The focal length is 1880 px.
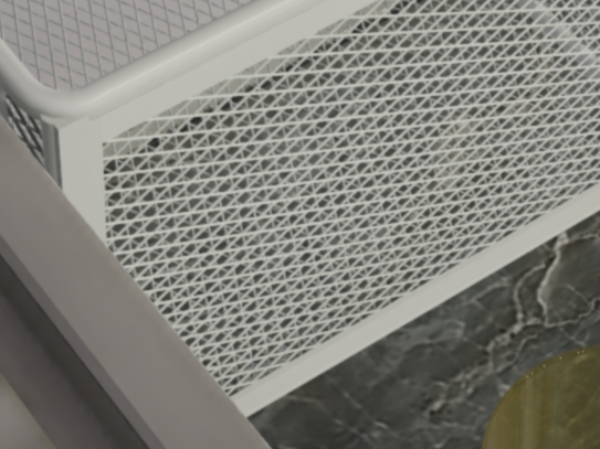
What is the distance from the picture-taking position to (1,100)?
0.807 feet

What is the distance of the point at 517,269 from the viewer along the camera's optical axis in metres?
0.690

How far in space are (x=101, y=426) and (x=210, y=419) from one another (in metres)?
0.017

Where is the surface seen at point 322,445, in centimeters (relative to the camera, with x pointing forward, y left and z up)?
(65.0, -0.8, -7.6)

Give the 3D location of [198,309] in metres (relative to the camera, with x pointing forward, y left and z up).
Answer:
(0.294, 0.016, -0.013)

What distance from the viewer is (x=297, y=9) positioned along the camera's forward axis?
252 millimetres

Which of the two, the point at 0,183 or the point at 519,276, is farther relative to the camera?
the point at 519,276

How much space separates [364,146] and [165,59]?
0.182 ft

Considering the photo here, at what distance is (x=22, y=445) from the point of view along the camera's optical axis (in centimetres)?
20.4

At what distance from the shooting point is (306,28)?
256 millimetres

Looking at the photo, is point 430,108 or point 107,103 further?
point 430,108

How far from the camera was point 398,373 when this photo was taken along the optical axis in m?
0.666

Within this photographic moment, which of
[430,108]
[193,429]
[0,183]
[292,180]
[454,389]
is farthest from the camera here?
[292,180]

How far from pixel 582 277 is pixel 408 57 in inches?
4.78

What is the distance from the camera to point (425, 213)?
2.314ft

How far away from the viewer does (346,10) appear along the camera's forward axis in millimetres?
259

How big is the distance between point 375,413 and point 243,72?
17.3 cm

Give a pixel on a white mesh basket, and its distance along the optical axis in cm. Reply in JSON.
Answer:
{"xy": [213, 61], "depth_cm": 24.8}
